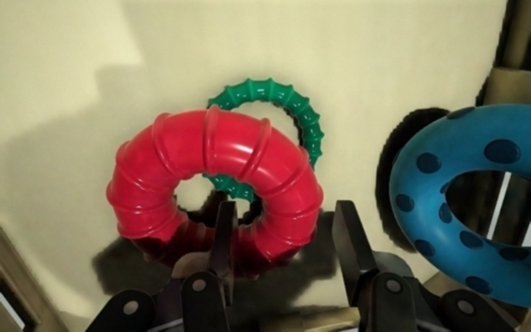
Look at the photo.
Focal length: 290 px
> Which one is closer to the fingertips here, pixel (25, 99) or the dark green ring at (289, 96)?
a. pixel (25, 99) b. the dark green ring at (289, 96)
b
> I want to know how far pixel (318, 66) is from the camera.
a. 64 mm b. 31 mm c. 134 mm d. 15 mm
c
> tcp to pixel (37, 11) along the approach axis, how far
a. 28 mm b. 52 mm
a
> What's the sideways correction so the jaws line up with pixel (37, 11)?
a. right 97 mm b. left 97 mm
b
